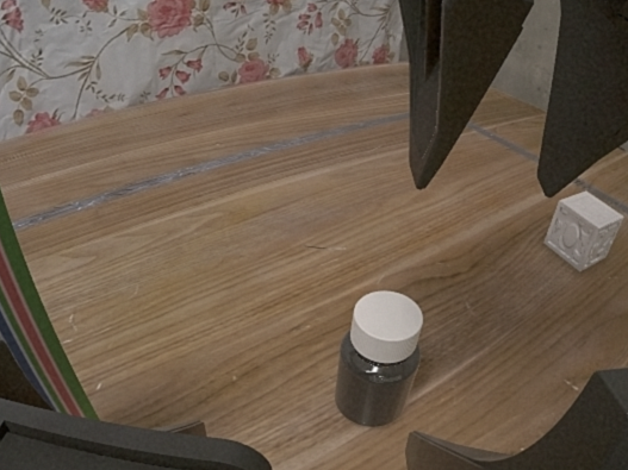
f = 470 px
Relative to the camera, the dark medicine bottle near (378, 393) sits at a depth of 245 millimetres.
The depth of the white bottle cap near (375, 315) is 239 millimetres.
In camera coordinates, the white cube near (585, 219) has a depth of 381 millimetres.
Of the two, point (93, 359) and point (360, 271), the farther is point (360, 271).
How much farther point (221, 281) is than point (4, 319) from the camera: 252 millimetres.
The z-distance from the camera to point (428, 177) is 148 millimetres.
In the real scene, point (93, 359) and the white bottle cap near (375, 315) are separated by 204 millimetres, point to point.
